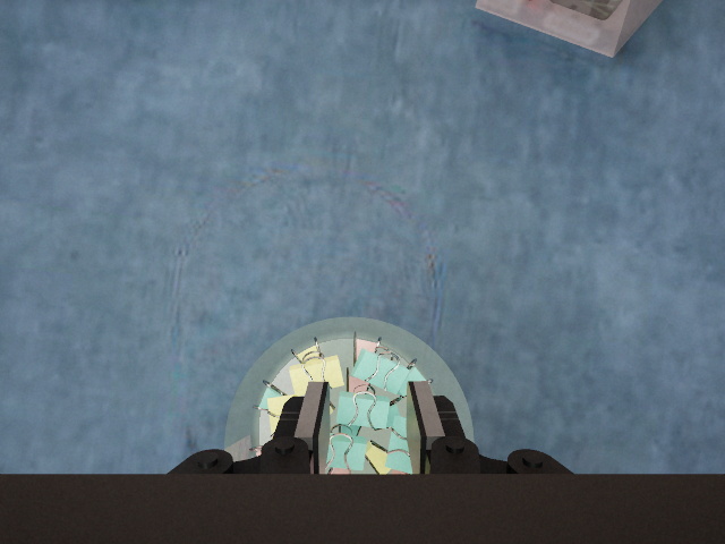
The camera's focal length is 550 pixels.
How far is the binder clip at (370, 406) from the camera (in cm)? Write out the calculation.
True span ~ 2.1 cm
Edge pixels: (338, 403), (388, 408)
Span in the image = sqrt((388 - 338)**2 + (408 - 403)**2) = 50 px
Depth = focal length * true span / span in the image = 550 * 2.1 / 50 = 23.1 cm
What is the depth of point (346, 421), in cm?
23.1
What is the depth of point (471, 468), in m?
0.13
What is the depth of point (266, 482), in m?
0.02
